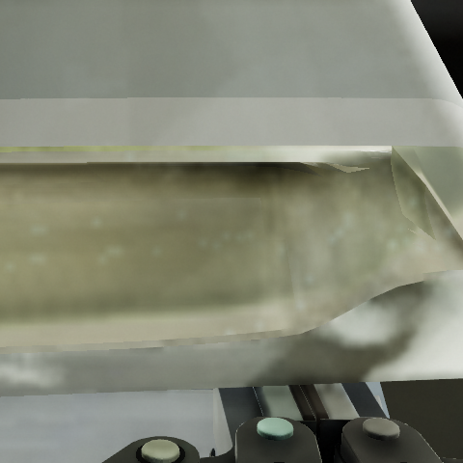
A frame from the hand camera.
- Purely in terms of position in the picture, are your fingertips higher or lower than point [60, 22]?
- The fingertips are lower in the picture.
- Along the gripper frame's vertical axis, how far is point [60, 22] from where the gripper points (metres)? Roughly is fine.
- Jog 0.07 metres up.
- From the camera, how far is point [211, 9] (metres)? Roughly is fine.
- I'd say 0.17 metres.
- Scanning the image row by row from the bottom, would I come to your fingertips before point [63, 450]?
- No.
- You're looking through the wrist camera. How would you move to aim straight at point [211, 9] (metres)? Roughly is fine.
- 0.01 metres left and 0.08 metres up should do it.
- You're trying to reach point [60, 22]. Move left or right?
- Left, no doubt.
